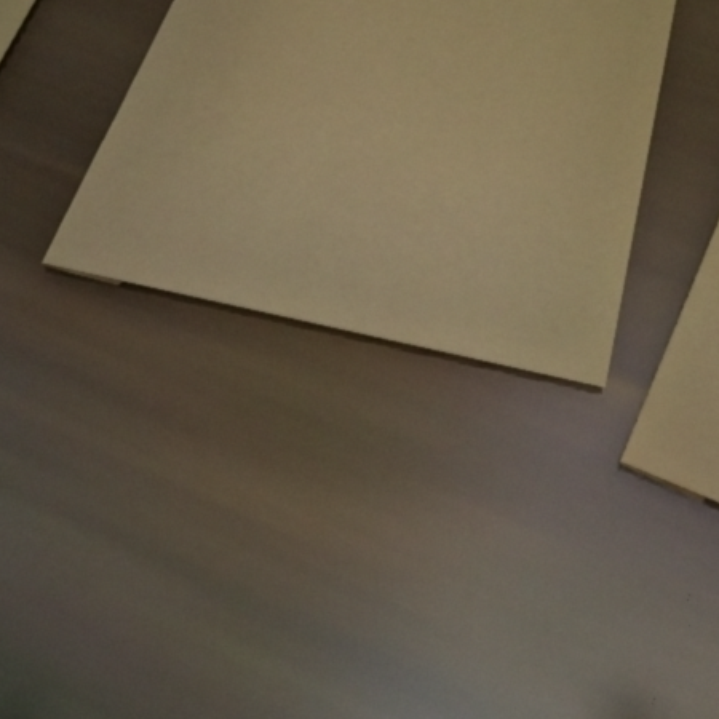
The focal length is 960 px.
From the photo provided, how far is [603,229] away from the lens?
0.185 metres

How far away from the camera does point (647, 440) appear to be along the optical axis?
163 mm

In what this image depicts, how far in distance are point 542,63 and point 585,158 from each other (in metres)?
0.027

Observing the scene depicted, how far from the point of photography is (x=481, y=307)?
17.7 cm

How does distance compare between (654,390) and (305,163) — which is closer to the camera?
(654,390)

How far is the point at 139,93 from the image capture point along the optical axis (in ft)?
0.676

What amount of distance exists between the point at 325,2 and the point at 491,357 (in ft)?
0.315

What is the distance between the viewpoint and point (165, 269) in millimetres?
183

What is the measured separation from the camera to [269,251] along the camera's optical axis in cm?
18.5

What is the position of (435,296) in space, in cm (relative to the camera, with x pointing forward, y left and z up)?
(17.9, -1.4, 1.2)

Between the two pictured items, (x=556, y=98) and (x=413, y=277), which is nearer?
(x=413, y=277)

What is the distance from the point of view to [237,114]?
202 mm

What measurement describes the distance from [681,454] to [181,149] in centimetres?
11.4

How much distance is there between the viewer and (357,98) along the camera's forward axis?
8.03 inches

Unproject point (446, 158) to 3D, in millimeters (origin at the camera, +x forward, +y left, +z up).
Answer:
(195, -18, 40)

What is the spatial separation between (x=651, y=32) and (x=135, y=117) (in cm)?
11.1

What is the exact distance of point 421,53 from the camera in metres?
0.210

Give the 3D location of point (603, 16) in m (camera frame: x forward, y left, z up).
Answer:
(0.214, -0.053, 0.074)

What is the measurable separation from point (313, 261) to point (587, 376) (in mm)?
55

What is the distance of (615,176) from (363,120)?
0.171ft
